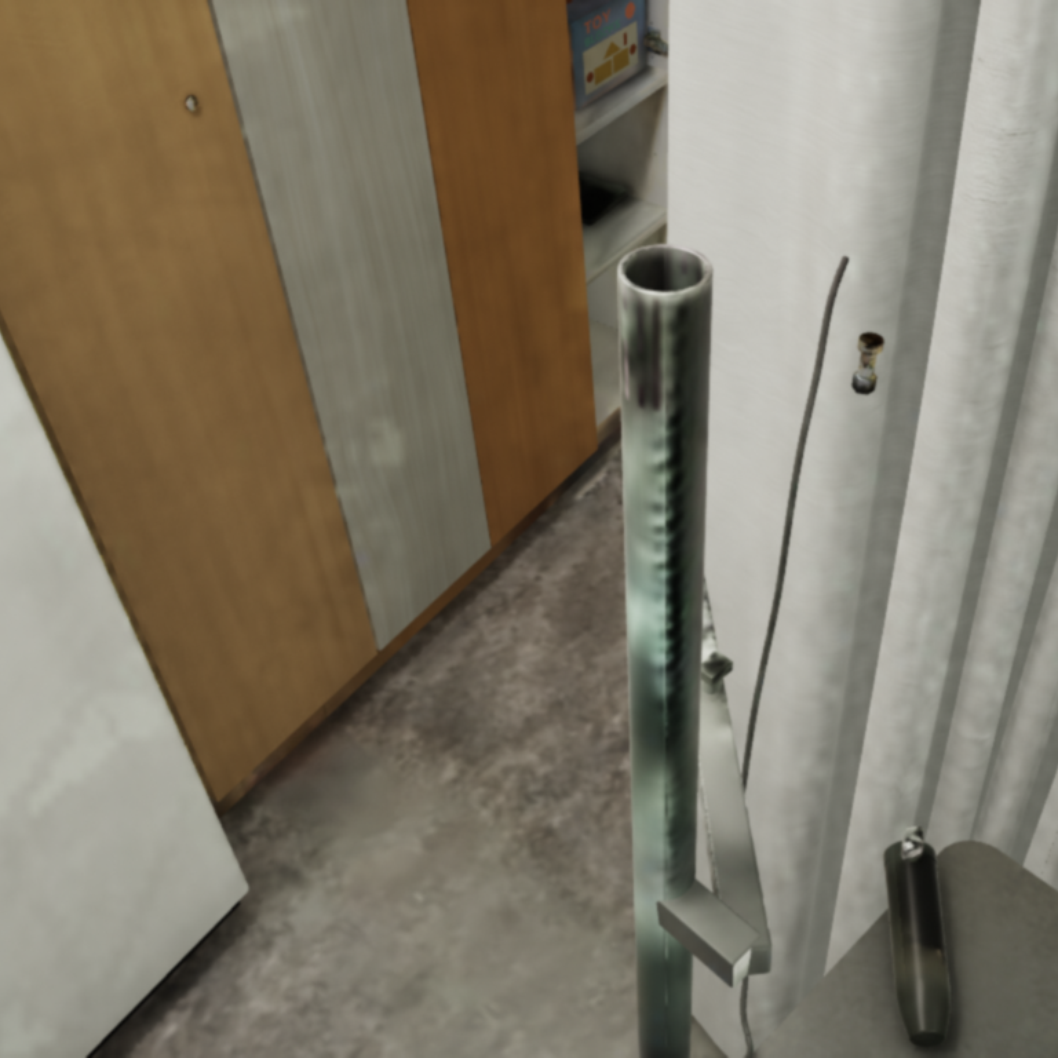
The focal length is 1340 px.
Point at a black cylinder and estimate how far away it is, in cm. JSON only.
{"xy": [923, 987], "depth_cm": 94.0}
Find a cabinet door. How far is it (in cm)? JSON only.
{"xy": [524, 227], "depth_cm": 218.2}
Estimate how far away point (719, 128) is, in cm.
103.4
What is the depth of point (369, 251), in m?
1.894
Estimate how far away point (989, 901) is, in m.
1.031
